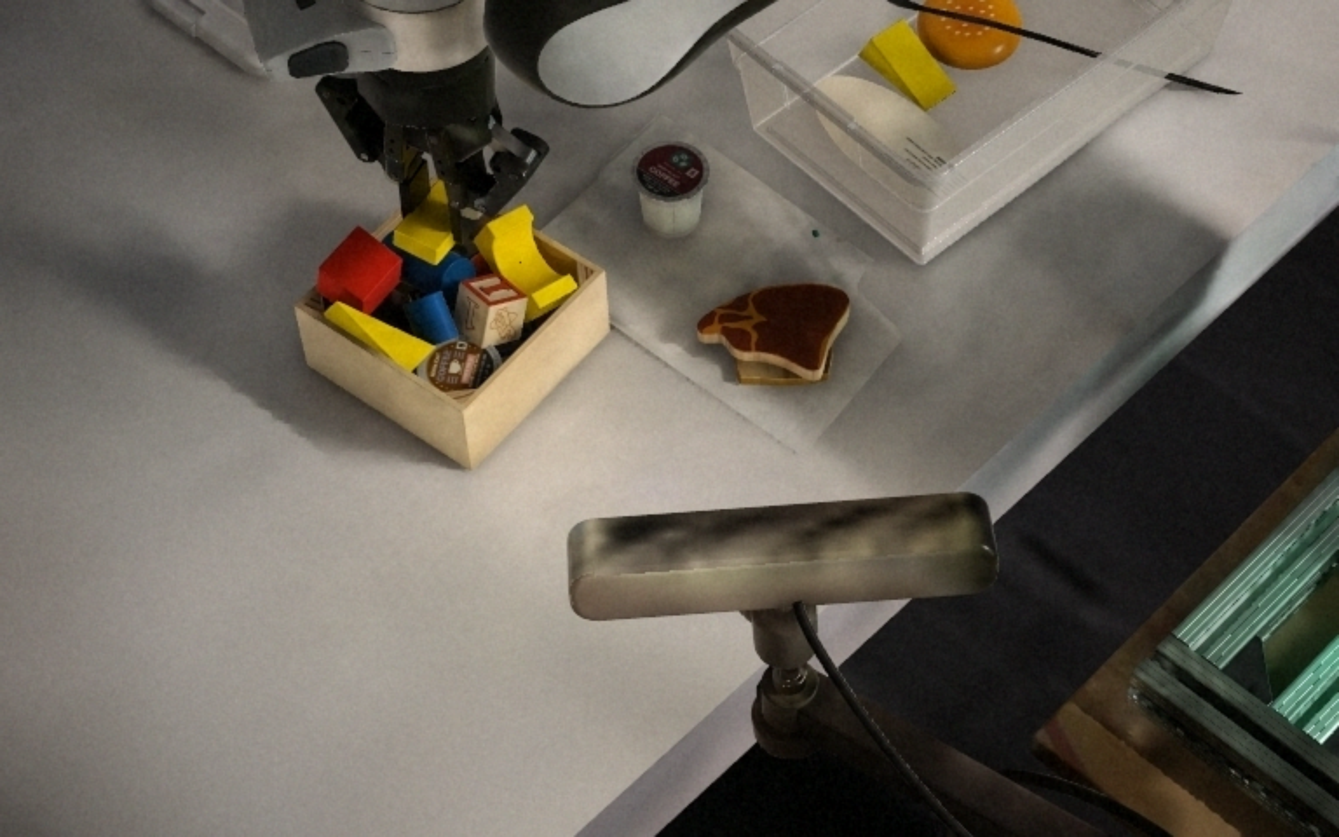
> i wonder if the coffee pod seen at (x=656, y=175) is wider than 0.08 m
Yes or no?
No.
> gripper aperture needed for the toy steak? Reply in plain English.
About 0.07 m, judging by the image.
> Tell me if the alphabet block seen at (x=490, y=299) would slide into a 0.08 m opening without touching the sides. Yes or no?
Yes.
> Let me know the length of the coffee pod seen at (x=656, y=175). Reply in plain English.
Around 0.06 m, longest side.
